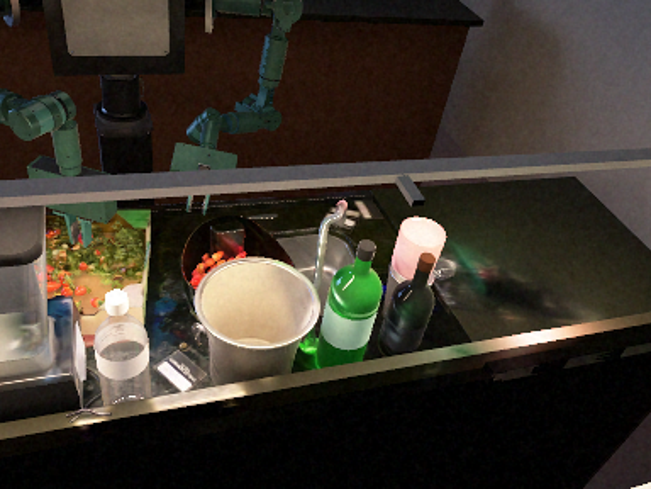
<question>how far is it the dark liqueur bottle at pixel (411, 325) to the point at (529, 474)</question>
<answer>~1.16m.</answer>
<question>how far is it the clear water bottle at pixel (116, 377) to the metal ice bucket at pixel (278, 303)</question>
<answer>~0.35m.</answer>
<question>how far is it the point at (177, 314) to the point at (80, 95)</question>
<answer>~1.56m.</answer>
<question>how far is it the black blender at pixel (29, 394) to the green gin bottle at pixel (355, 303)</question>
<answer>~0.56m.</answer>
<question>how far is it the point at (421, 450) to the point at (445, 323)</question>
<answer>~0.83m.</answer>
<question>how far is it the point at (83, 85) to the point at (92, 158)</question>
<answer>~0.35m.</answer>
